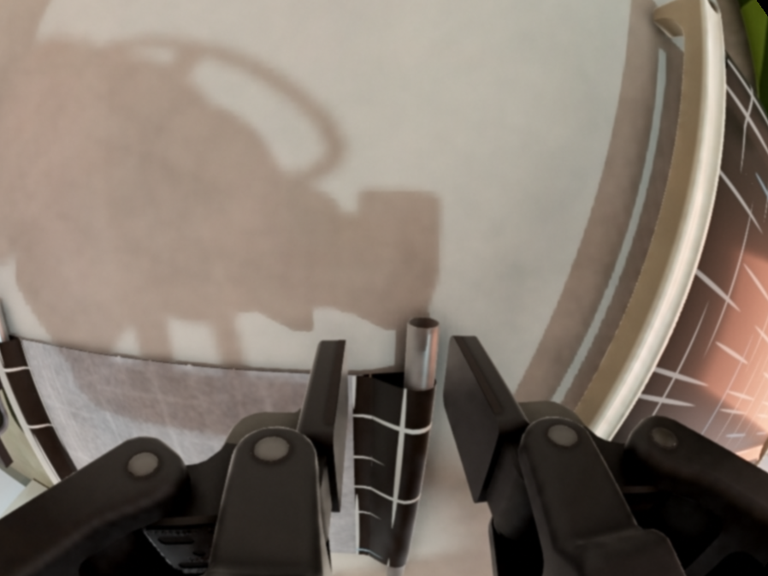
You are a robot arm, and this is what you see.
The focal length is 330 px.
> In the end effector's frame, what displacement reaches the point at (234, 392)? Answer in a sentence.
The fingertips need to go 62 millimeters to the left, 31 millimeters down and 29 millimeters forward.
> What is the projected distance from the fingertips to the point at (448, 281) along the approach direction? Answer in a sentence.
The point at (448, 281) is 33 millimeters ahead.
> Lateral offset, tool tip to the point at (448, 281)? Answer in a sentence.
My estimate is 20 millimeters to the right.
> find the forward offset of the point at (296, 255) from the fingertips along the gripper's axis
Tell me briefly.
Something like 33 millimeters.
